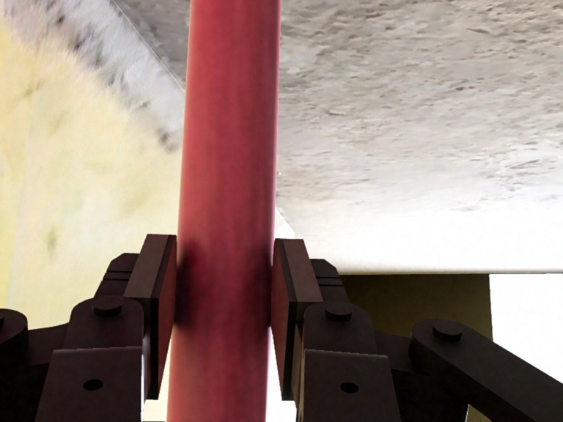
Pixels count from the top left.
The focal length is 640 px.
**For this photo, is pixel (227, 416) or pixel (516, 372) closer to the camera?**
Pixel (516, 372)

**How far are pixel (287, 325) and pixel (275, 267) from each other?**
About 30 mm

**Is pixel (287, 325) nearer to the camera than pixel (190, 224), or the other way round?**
Pixel (287, 325)

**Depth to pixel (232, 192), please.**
About 154 mm

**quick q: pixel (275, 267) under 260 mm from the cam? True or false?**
True

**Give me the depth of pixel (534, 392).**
About 96 mm

